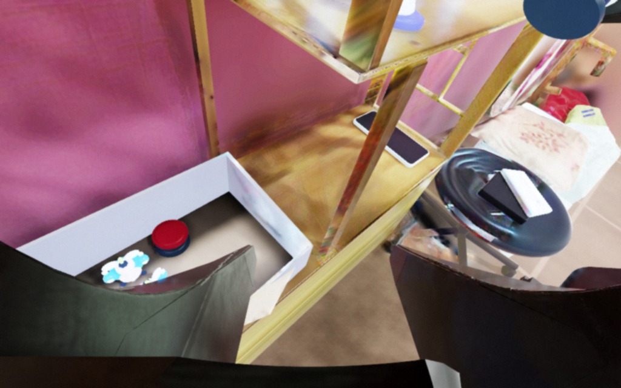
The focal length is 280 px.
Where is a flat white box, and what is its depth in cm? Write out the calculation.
Location: (530, 194)
Edges: (507, 169), (541, 214)
Apparent span = √((541 - 507)² + (214 - 169)²) = 56 px
True span ≈ 14.6 cm
Distance from the camera = focal length · true span / apparent span = 280 · 14.6 / 56 = 73.0 cm
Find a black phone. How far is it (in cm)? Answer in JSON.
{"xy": [412, 149], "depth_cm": 60.6}
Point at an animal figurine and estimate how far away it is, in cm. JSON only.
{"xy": [133, 261], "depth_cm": 33.3}
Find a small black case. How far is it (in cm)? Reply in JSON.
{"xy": [496, 185], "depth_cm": 72.0}
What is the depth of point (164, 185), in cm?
34.8
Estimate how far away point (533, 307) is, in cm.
5.4
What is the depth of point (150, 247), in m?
0.38
